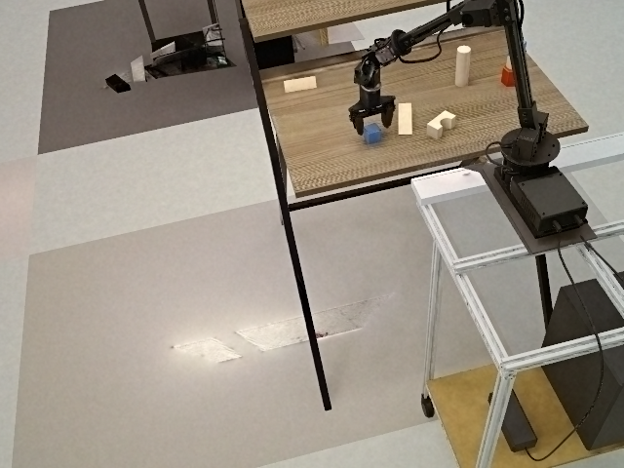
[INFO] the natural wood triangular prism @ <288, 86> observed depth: 155 centimeters.
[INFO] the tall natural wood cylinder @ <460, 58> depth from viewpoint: 146 centimeters.
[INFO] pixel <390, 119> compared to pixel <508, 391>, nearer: Pixel <508, 391>.
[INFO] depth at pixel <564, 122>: 140 centimeters.
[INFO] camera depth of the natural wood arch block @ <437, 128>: 138 centimeters.
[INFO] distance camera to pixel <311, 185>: 133 centimeters.
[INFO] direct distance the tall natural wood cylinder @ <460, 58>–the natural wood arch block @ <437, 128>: 20 centimeters.
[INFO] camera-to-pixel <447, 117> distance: 140 centimeters.
